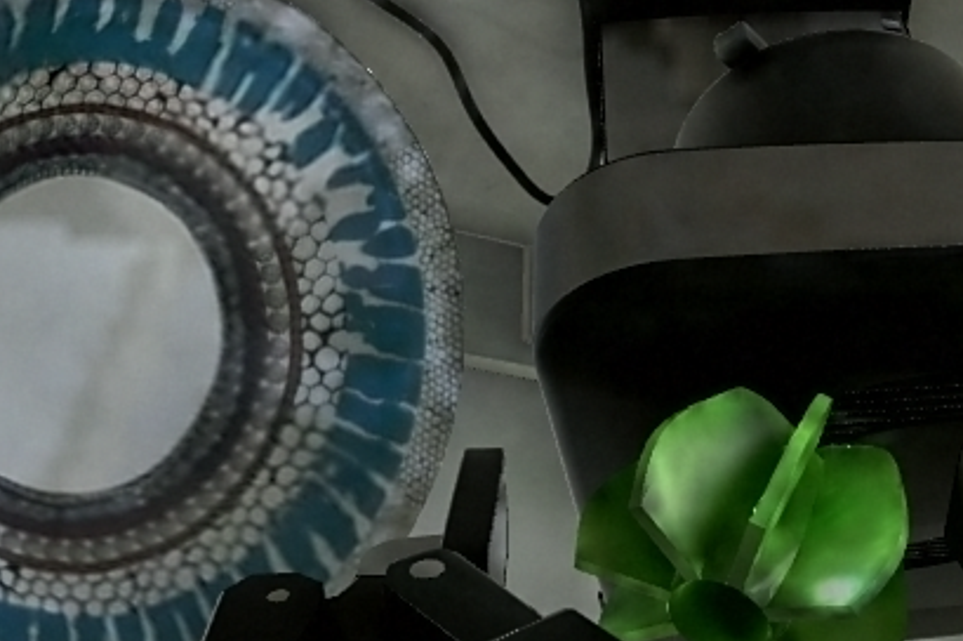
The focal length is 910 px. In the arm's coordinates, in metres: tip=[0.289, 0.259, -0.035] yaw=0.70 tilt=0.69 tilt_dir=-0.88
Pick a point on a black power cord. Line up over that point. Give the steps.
Black power cord: pixel (500, 149)
Going straight down, the gripper lands at: (721, 409)
Offset right in the image ≈ -0.067 m
Offset up in the image ≈ -0.216 m, after correcting for the viewing angle (in raw pixels, the point is above the landing spot)
Image right, in the arm's axes = (cos(yaw), sin(yaw)) = (cos(0.70), sin(0.70)) = (0.765, 0.644)
Image up, in the arm's axes = (-sin(yaw), cos(yaw)) = (-0.644, 0.765)
Move = offset right · image right + offset up · image up = -0.067 · (0.765, 0.644) + (-0.216) · (-0.644, 0.765) = (0.088, -0.208) m
Goal = tip + move = (0.289, 0.259) + (0.088, -0.208) = (0.377, 0.051) m
Distance to move = √(0.088² + (-0.208)²) = 0.226 m
Lined up before moving (within 0.02 m)? 0.226 ≥ 0.02, so no
